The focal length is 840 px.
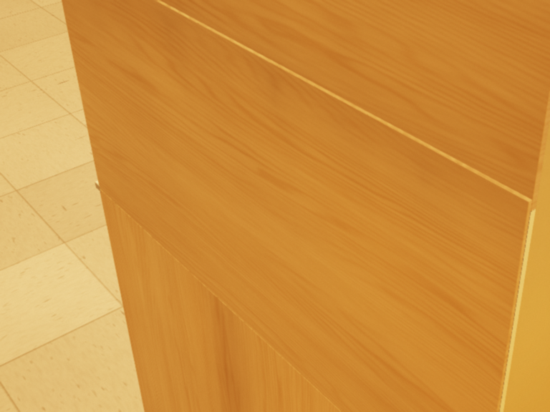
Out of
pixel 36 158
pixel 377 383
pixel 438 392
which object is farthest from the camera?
pixel 36 158

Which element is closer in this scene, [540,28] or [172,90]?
[540,28]

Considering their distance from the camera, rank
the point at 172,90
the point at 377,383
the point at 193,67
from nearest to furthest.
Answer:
the point at 377,383, the point at 193,67, the point at 172,90

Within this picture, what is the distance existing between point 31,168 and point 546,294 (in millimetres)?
2059

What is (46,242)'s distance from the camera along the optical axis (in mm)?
2080

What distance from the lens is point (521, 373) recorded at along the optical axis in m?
0.532

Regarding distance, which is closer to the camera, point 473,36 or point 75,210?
point 473,36

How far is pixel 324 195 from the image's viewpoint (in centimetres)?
60.7

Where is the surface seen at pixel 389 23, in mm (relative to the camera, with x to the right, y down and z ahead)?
(66, -105, 483)

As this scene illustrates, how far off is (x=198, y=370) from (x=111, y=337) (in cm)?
85.0

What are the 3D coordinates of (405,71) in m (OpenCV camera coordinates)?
(0.076, -0.078, 0.488)

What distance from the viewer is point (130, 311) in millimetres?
1113

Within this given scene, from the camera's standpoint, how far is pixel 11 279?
1.966 meters

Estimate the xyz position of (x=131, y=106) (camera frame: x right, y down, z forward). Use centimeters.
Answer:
(-14.4, -10.0, 83.9)

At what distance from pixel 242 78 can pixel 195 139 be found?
12.3 centimetres

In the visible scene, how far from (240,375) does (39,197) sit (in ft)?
4.951

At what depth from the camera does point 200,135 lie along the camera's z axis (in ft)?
2.415

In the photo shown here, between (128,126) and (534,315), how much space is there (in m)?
0.497

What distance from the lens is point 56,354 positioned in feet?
5.757

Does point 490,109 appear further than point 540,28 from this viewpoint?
Yes

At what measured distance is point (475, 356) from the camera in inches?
20.95

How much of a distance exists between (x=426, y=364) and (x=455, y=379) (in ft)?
0.091

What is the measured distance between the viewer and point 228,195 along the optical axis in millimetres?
735
